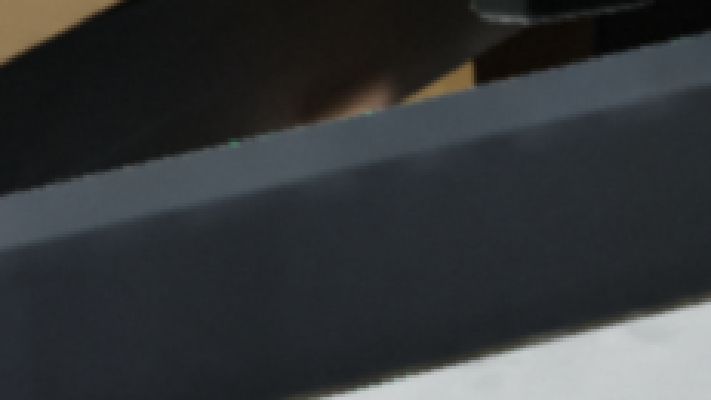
Question: What's the distance to pixel (121, 93) from the camera position (centimetres)?
Answer: around 102.0 cm

Question: What depth would a depth sensor at the camera report for pixel (690, 290) (centimetres)?
Answer: around 65.0 cm

Question: Which lies at a shorter distance from the camera: pixel (124, 66) or pixel (678, 29)?
Answer: pixel (124, 66)

Question: Which one's further back, pixel (173, 35) or pixel (115, 336)?
Answer: pixel (173, 35)

Question: depth of pixel (481, 192)
Report lengths in centimetres.
Answer: around 63.2 cm

